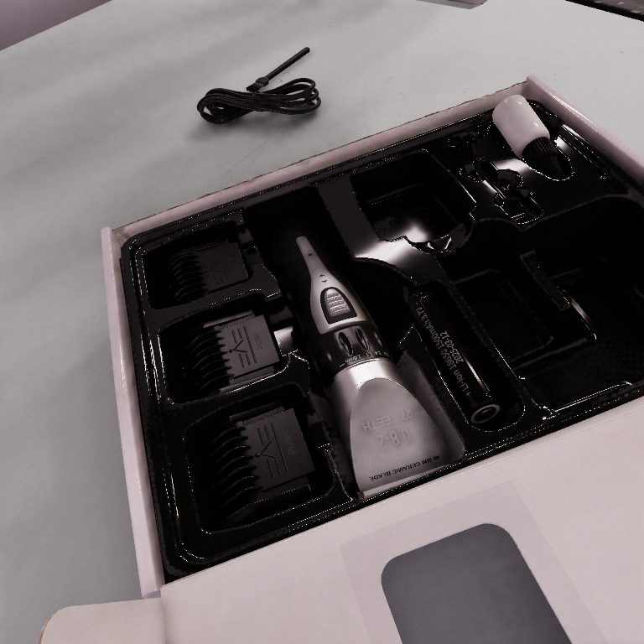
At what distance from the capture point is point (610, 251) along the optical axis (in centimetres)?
30.2

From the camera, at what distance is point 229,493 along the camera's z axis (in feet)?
0.75

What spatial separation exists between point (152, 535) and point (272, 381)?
0.08m

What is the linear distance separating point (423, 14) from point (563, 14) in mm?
129

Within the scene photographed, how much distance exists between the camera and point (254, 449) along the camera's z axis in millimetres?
237

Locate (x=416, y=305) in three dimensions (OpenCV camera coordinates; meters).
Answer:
(0.044, -0.008, 0.269)

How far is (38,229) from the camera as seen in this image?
45.3 centimetres

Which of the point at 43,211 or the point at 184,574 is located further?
the point at 43,211

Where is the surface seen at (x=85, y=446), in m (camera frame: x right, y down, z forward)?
(-0.129, 0.068, 0.314)

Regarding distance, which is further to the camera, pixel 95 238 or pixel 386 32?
pixel 386 32

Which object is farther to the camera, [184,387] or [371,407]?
[184,387]

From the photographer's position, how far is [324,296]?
27.8 centimetres

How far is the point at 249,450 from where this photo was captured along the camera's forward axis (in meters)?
0.24

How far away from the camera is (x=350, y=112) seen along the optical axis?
47.6cm

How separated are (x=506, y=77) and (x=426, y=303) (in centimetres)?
29.3

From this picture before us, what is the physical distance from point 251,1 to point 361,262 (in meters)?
0.51

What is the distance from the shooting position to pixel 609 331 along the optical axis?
28.1cm

